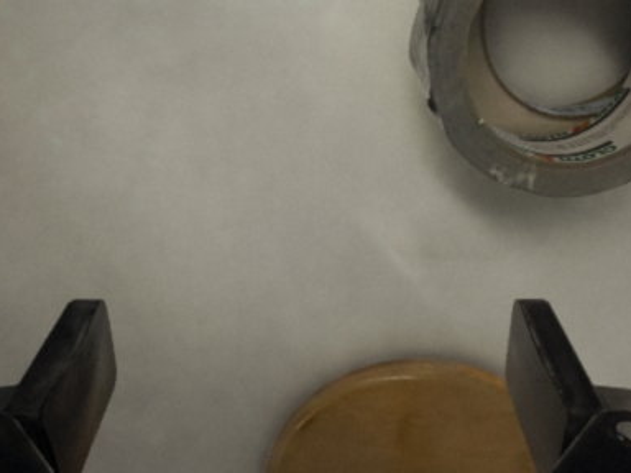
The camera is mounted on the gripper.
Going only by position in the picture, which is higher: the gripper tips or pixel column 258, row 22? Pixel column 258, row 22.
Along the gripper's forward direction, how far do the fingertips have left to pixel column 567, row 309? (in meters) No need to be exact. 0.16 m.
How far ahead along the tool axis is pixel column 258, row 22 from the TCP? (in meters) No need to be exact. 0.18 m.
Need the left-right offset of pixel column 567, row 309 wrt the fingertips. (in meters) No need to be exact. 0.12 m right.
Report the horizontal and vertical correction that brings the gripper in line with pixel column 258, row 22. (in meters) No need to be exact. 0.03 m left, 0.03 m up.
